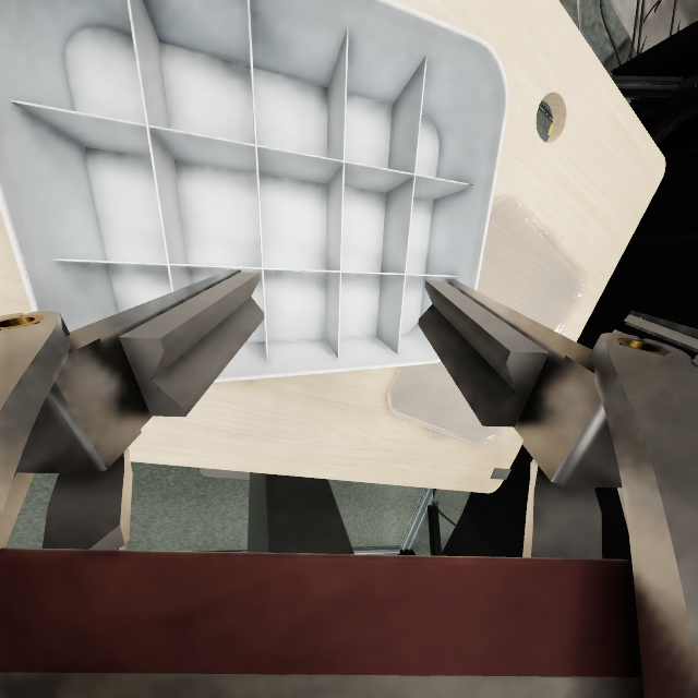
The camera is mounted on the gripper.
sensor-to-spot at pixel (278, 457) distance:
31 centimeters
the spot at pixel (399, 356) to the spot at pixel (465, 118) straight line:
22 centimeters
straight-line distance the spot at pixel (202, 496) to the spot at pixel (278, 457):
86 centimeters
